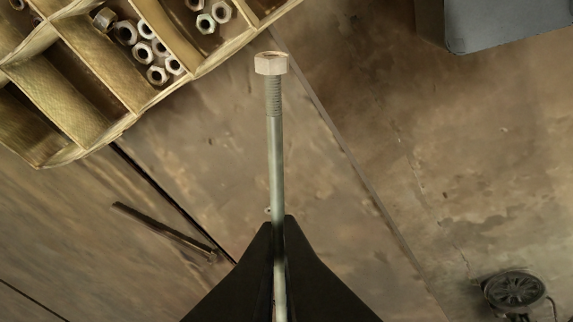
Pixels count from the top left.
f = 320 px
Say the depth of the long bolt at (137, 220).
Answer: The distance between the lens and the long bolt at (137, 220) is 27.3 centimeters.
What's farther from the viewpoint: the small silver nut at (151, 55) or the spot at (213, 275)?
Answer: Comparing the spot at (213, 275) and the small silver nut at (151, 55), the more distant object is the spot at (213, 275).
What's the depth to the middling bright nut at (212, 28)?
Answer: The camera is separated from the middling bright nut at (212, 28) by 19.4 centimeters.
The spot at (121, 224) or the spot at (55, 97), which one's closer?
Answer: Weighing the spot at (55, 97) against the spot at (121, 224) for camera distance, the nearer is the spot at (55, 97).
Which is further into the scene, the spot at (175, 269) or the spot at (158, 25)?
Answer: Of the spot at (175, 269) and the spot at (158, 25), the camera is farther from the spot at (175, 269).
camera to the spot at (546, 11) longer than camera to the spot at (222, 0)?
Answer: Yes.
